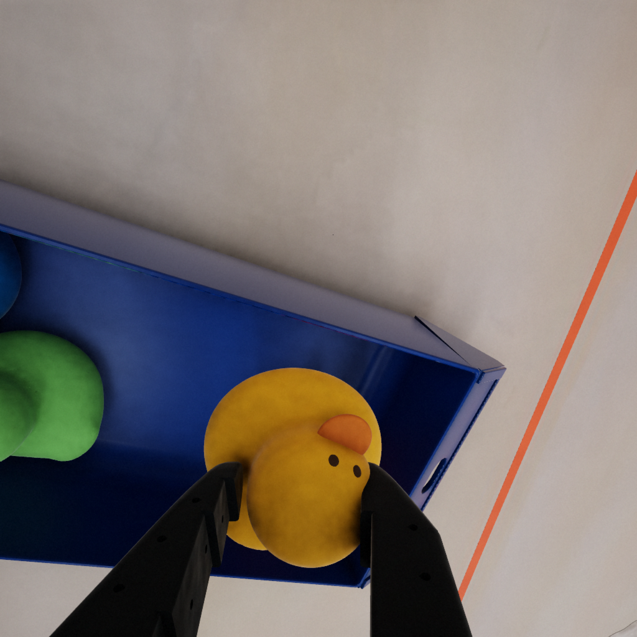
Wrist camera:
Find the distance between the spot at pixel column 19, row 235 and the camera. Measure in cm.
Roughly 10.6 cm.

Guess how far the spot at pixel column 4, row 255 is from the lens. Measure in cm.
Roughly 13.6 cm from the viewpoint.

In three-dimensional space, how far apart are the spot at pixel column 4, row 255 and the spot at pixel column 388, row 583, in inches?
Close to 5.3 in.

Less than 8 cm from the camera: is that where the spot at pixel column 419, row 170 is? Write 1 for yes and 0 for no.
0

